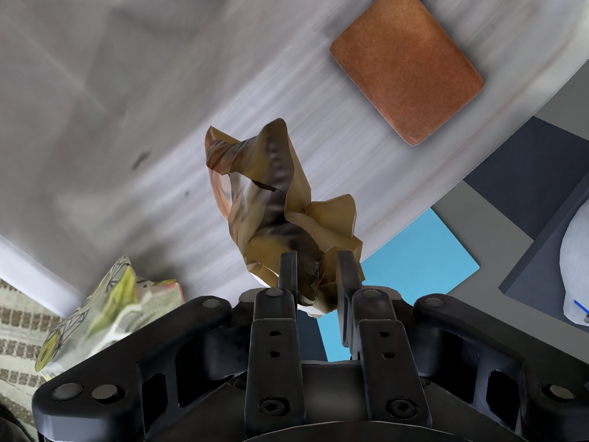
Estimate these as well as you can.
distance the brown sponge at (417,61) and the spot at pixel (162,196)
About 232 mm.
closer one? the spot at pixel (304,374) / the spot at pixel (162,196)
The spot at pixel (304,374).
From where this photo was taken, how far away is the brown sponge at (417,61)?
About 384 mm.
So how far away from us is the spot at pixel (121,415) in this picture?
About 106 mm.
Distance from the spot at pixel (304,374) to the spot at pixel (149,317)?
About 303 mm.
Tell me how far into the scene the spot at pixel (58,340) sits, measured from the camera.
About 393 mm.
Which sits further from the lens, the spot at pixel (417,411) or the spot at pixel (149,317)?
The spot at pixel (149,317).
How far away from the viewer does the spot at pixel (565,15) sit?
About 376 mm.
